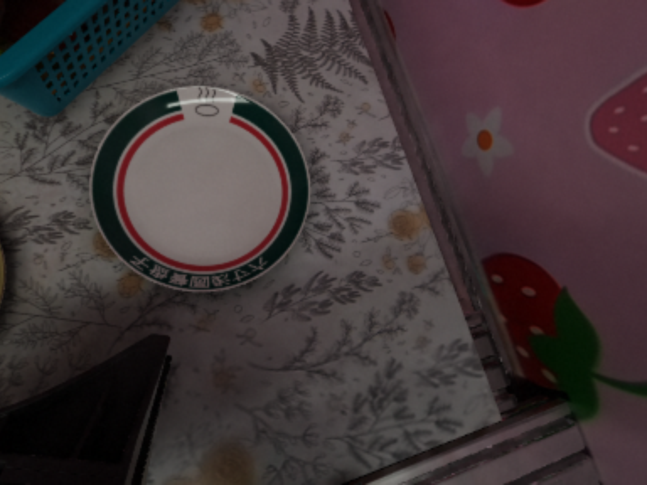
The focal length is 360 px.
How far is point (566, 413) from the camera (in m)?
0.320
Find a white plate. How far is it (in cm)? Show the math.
Location: (160, 202)
Opposite edges: (89, 188), (309, 188)
Apparent size = 309 - 89 = 220 px
Physical size ≈ 18.2 cm
Distance = focal length × physical size / apparent size = 360 × 18.2 / 220 = 29.8 cm
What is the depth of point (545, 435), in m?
0.315
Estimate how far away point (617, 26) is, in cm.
22.1
